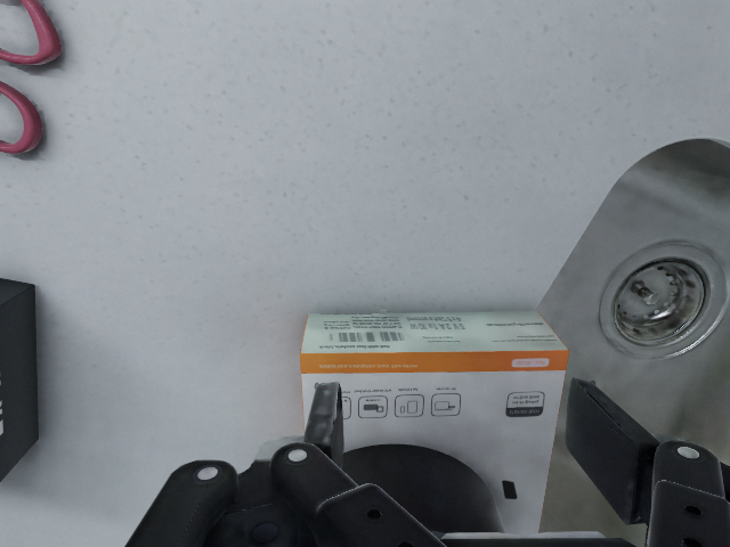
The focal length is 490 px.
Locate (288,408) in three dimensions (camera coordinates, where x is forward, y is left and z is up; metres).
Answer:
(0.284, 0.045, -0.079)

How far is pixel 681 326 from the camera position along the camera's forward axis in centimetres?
45.0

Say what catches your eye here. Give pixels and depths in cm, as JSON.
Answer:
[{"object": "sink drain strainer", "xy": [670, 292], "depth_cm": 46.1}, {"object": "scissors", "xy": [47, 40], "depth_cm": 20.4}]

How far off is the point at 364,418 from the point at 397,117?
0.14 metres

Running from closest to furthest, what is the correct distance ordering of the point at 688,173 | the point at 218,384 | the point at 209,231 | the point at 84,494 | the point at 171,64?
the point at 171,64
the point at 209,231
the point at 218,384
the point at 84,494
the point at 688,173

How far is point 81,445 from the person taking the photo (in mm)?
291

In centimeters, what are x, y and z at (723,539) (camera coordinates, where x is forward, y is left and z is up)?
(7.8, -5.7, -4.2)

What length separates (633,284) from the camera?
45.8 centimetres

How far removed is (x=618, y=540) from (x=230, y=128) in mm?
211

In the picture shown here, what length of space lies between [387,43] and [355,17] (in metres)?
0.02

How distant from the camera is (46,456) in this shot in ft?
0.96

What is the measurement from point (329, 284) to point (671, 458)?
0.18 meters

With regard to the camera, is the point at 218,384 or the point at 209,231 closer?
the point at 209,231

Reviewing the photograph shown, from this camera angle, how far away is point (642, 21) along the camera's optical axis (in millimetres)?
214

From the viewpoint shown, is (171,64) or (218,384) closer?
(171,64)

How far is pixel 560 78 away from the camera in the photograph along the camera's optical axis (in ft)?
0.73

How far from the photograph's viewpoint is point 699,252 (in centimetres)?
41.9

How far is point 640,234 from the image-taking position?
410 millimetres
